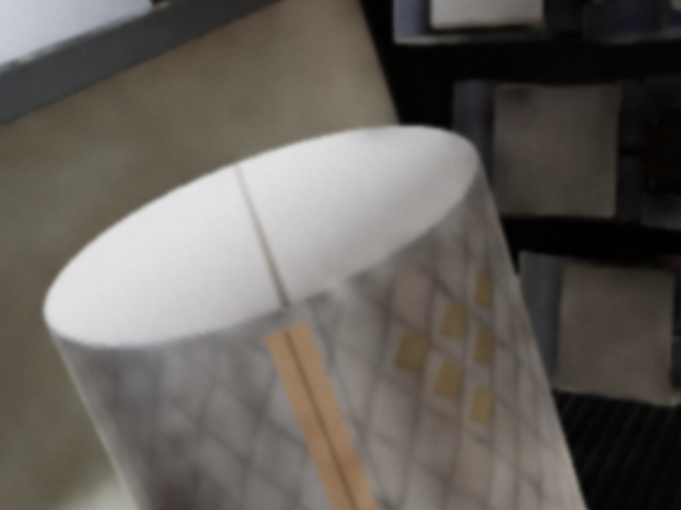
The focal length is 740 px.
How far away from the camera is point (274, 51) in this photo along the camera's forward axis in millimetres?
587

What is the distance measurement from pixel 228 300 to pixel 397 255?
2.5cm

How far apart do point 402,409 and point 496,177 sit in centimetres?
6.4

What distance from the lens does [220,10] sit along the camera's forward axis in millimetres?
211

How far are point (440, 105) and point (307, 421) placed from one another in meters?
0.600

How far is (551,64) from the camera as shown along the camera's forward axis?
601mm

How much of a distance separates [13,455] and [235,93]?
294 mm

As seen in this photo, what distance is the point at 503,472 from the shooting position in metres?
0.125

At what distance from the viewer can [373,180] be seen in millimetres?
134

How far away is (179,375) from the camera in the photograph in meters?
0.105

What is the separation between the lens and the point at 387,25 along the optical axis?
0.663 metres

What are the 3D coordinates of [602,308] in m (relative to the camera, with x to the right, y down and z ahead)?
(0.053, 0.010, 0.166)

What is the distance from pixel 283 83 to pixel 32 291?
26.9 cm

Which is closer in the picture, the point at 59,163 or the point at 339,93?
the point at 59,163

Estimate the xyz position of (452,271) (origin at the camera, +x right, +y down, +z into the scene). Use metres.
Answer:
(0.016, 0.002, 0.113)

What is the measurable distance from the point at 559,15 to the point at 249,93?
451mm

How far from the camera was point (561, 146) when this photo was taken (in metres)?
0.154

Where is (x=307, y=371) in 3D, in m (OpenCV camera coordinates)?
(-0.005, 0.015, 0.104)

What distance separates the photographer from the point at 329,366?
0.344 ft
